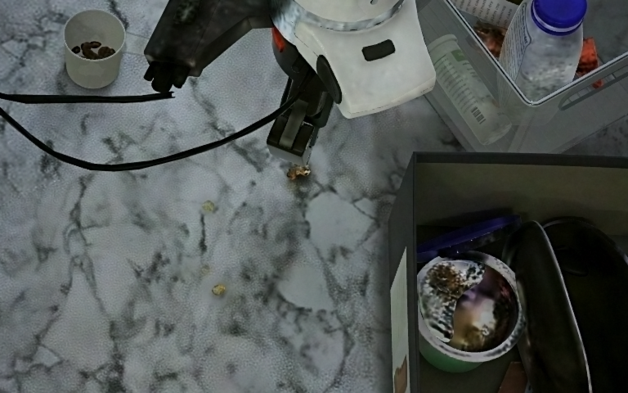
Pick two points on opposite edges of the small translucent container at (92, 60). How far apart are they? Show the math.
Real size ≈ 6.1 cm
Endpoints: (77, 84), (118, 19)
Size in the image = √((118 - 77)² + (84 - 19)²) = 77 px
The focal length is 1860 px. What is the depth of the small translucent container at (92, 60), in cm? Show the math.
Distance from the camera = focal length × real size / size in the image = 1860 × 6.1 / 77 = 147.4 cm
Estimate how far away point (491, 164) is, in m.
1.328
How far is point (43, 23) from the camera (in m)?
1.464
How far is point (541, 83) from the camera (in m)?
1.392
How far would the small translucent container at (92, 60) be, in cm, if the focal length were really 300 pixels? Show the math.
Distance from the camera = focal length × real size / size in the image = 300 × 6.1 / 77 = 23.8 cm
